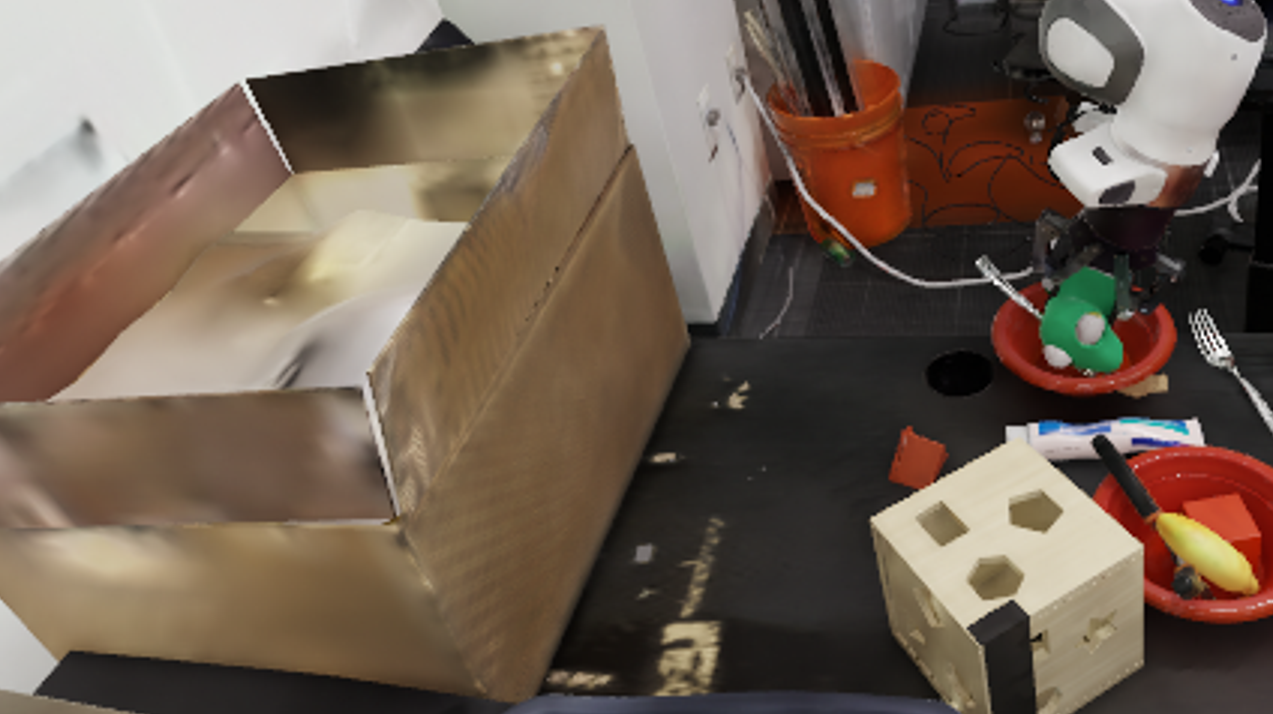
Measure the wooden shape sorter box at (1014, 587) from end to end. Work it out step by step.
Actual span ≈ 19.3 cm
Edge pixels: (942, 478), (1089, 698)
Span in pixels = √((1089 - 942)² + (698 - 478)²) = 265 px
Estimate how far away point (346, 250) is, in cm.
106.6
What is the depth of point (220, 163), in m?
1.169
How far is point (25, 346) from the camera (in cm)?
95.4
